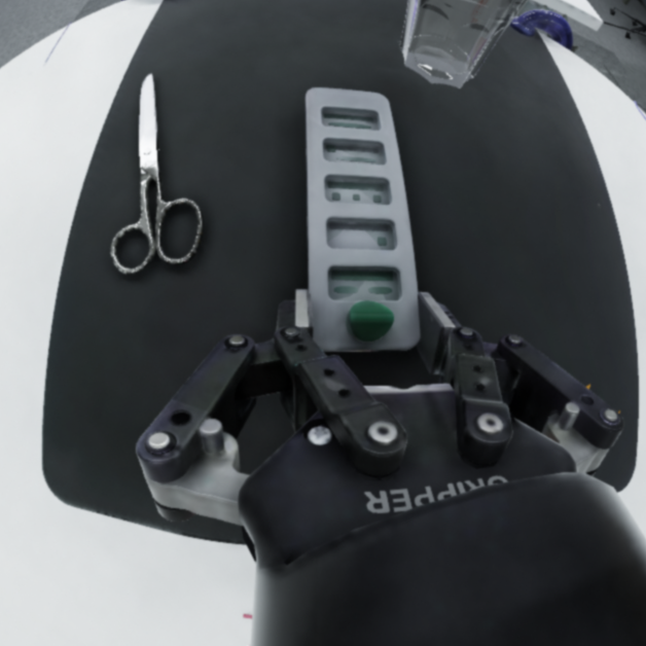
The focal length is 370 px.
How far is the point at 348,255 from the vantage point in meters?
0.161

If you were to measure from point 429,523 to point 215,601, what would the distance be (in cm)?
17.8

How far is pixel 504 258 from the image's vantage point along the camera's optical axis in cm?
18.8

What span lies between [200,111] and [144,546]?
0.835 feet

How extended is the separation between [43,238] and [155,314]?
0.098m

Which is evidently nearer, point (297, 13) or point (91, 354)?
point (91, 354)

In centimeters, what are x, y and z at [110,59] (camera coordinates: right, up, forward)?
(-16.5, 20.7, 19.9)

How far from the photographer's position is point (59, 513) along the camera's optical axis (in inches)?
5.82

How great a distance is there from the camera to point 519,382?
0.377 ft

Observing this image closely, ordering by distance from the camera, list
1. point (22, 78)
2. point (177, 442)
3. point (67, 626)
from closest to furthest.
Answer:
1. point (177, 442)
2. point (67, 626)
3. point (22, 78)

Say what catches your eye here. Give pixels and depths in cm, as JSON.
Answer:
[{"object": "scissors", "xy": [148, 98], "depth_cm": 18.7}, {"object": "clear cup", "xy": [445, 28], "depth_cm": 15.9}]

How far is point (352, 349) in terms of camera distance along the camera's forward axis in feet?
0.502

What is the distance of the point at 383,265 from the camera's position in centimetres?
16.2

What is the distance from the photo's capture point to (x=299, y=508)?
65mm

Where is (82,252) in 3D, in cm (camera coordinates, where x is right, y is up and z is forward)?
(-13.4, 3.8, 17.1)

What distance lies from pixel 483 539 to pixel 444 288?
159 millimetres

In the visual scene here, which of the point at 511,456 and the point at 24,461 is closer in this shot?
the point at 511,456

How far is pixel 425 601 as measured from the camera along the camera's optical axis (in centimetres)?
3.1
